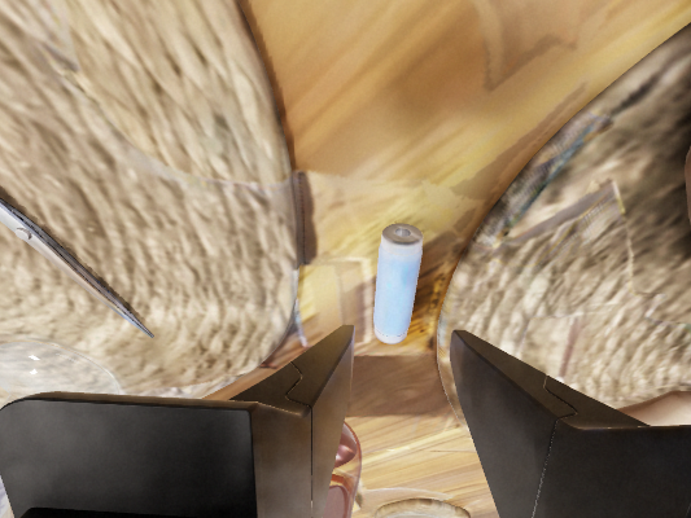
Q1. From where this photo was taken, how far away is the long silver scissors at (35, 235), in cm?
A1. 13.6 centimeters

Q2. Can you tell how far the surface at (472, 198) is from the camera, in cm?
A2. 11.9 centimeters

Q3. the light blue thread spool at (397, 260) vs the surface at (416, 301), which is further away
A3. the surface at (416, 301)

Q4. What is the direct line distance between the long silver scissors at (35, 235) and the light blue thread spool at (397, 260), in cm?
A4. 14.5 centimeters

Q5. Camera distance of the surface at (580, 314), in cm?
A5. 13.9 centimeters

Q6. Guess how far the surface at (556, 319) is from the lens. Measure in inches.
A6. 5.6 inches

